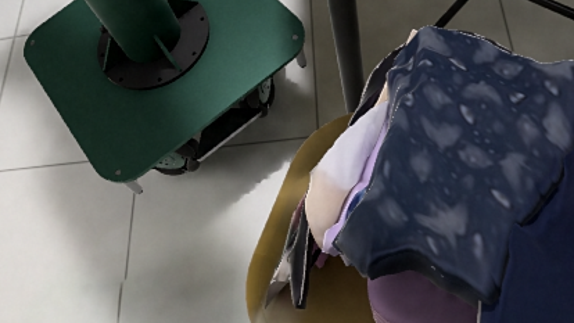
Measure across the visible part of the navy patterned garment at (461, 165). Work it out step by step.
Real size ~ 11.4 cm
Opposite edges: (382, 140), (550, 195)
Size in pixels = sqrt((550 - 382)**2 + (195 - 140)**2) = 177 px
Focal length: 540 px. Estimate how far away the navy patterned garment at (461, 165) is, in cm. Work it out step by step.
Depth = focal length * real size / size in pixels = 540 * 11.4 / 177 = 34.8 cm
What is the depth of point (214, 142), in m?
1.099
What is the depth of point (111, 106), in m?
1.089
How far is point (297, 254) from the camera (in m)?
0.470
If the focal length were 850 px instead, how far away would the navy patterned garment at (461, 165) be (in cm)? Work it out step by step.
Depth = focal length * real size / size in pixels = 850 * 11.4 / 177 = 54.7 cm
